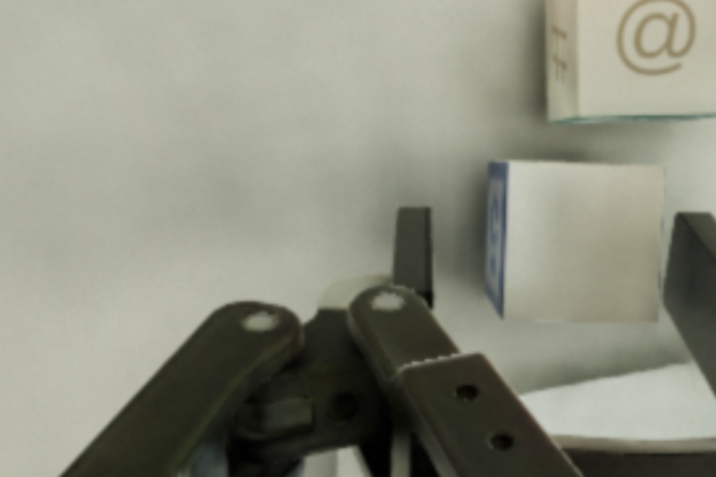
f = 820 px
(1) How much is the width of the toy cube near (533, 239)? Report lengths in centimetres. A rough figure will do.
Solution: 4 centimeters
